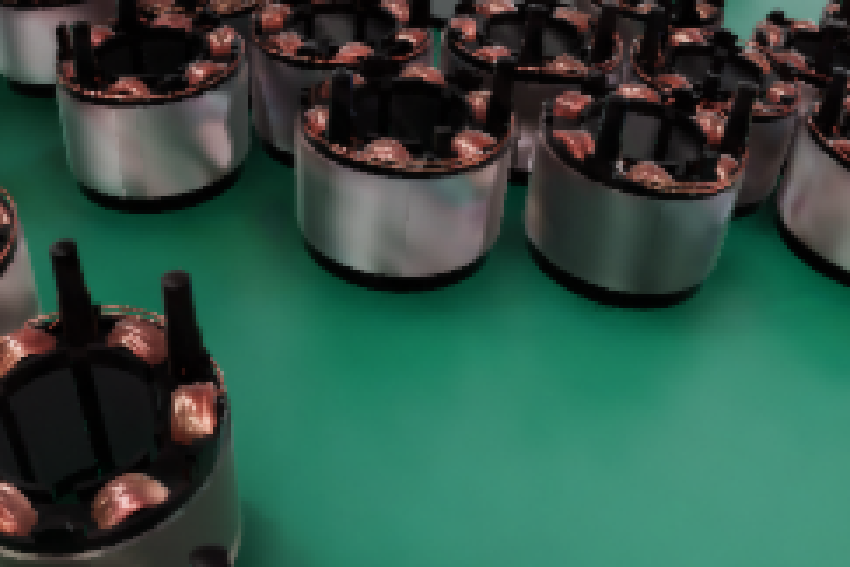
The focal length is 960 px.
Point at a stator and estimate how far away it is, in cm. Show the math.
Pixel: (431, 208)
Endpoints: (297, 170), (506, 176)
Size in pixels = sqrt((506 - 297)**2 + (176 - 170)**2) = 209 px
Actual size ~ 4.6 cm
Distance = focal length * actual size / size in pixels = 960 * 4.6 / 209 = 21.1 cm
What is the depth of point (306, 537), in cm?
17.1
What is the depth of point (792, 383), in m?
0.203
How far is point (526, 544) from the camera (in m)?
0.171
